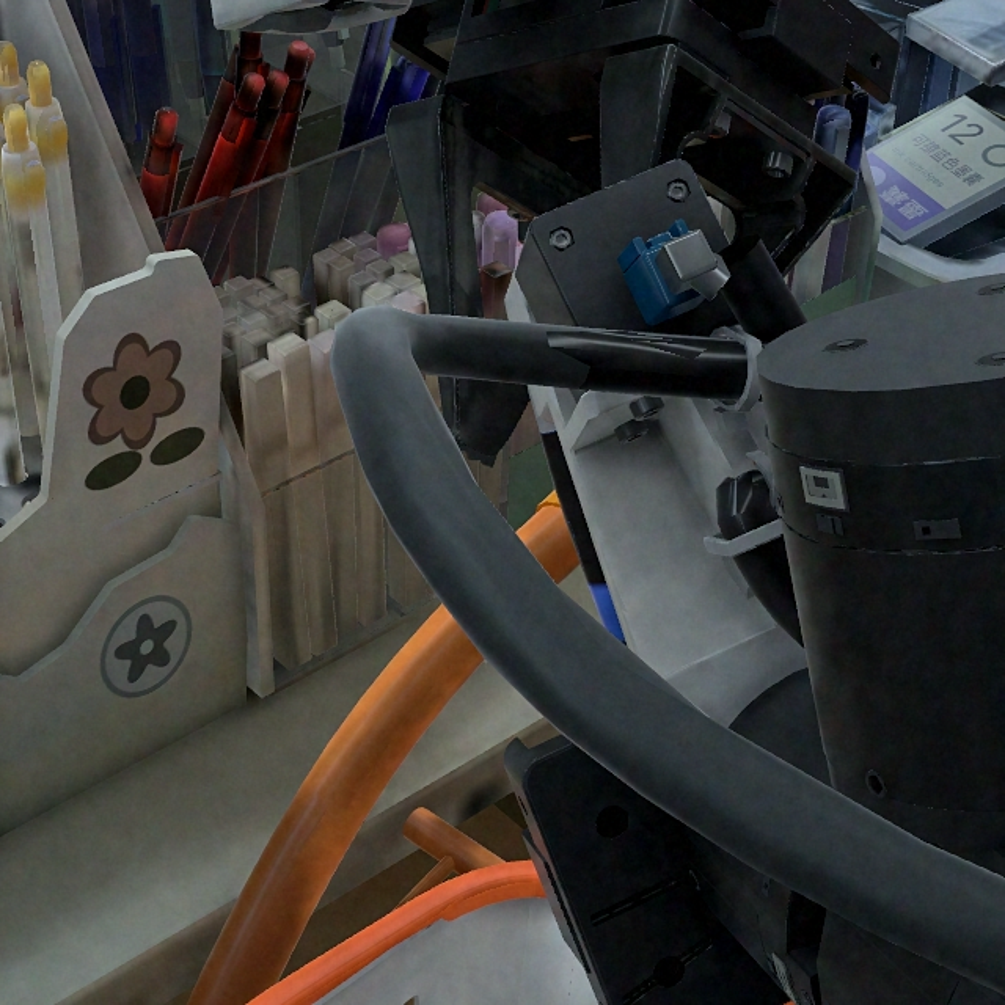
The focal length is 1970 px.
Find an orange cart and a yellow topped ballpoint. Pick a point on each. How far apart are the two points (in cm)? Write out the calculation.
Orange cart: pixel (248, 972), depth ≈ 58.5 cm
Yellow topped ballpoint: pixel (36, 247), depth ≈ 59.6 cm
Difference in the image plane ≈ 22.7 cm
Depth difference = 59.6 − 58.5 = 1.1 cm
Straight-line distance = √(difference in the image plane² + depth difference²) = √(22.7² + 1.1²) = 22.7 cm
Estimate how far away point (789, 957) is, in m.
0.30
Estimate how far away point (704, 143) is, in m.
0.41
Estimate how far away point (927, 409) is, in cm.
22.1
